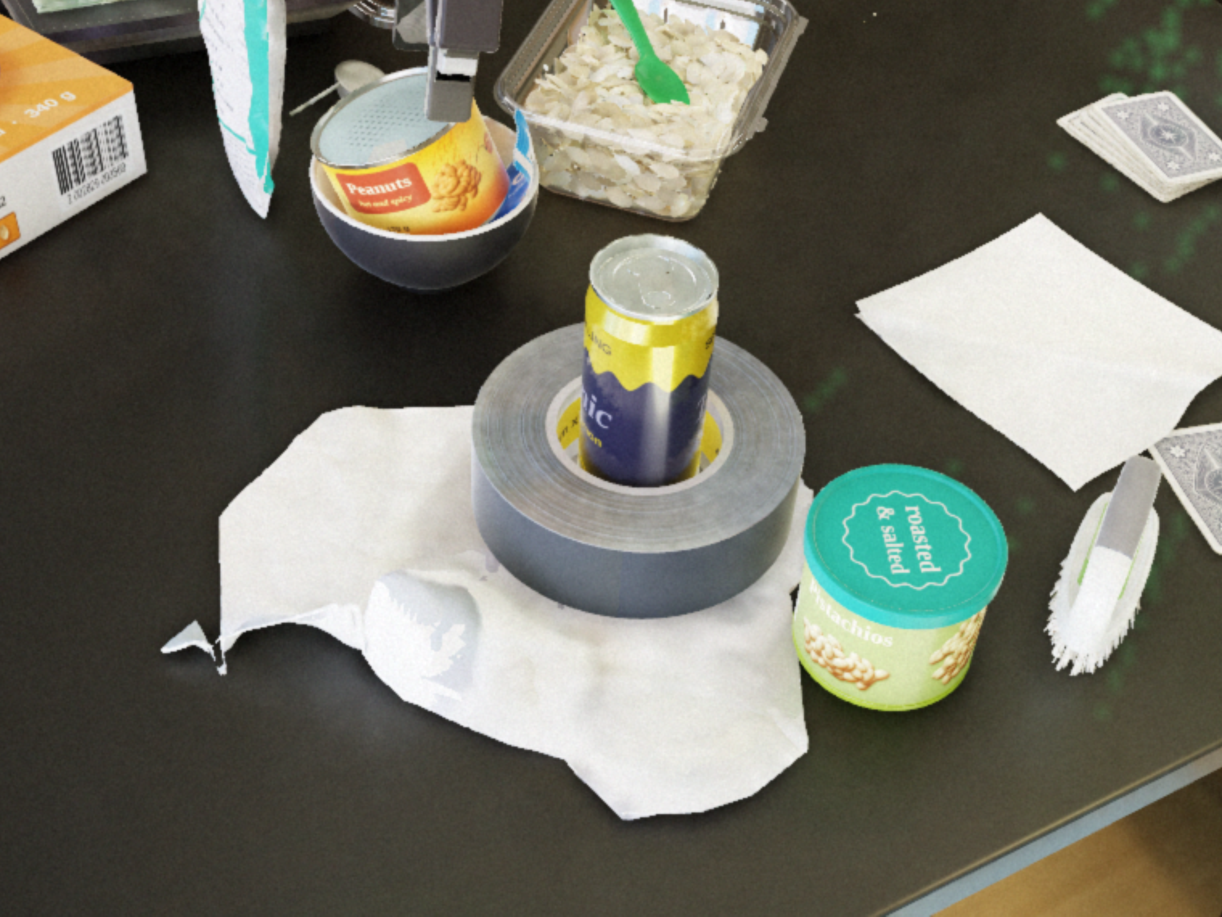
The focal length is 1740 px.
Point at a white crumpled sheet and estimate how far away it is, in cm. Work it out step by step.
Pixel: (655, 692)
Edge pixels: (220, 538), (798, 668)
Span in pixels = √((798 - 220)² + (668 - 538)²) = 592 px
Real span ≈ 27.0 cm
Depth = focal length × real span / span in pixels = 1740 × 27.0 / 592 = 79.4 cm
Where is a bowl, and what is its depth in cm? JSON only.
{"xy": [438, 258], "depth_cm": 87.1}
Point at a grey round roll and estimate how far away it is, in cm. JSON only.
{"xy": [619, 571], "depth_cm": 76.5}
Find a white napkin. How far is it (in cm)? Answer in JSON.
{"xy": [1121, 375], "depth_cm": 93.5}
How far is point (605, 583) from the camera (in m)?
0.77
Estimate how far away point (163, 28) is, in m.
1.01
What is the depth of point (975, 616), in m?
0.75
